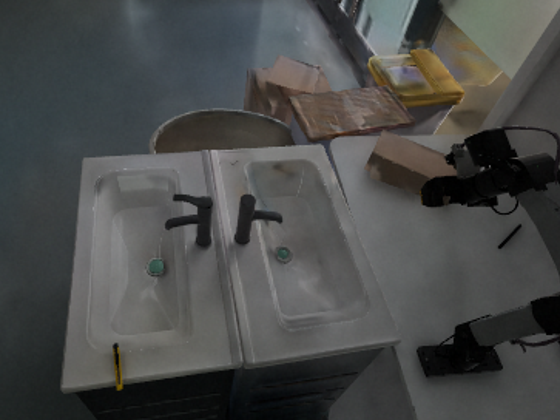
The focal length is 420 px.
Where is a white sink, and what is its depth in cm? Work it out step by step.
Pixel: (309, 244)
Endpoints: (226, 260), (360, 238)
Size in pixels = √((360 - 226)² + (260 - 238)²) = 136 px
Physical size ≈ 40.5 cm
Distance = focal length × physical size / size in pixels = 420 × 40.5 / 136 = 125.1 cm
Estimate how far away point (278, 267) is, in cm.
130.0
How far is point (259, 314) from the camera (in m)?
1.078
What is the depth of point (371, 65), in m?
2.264
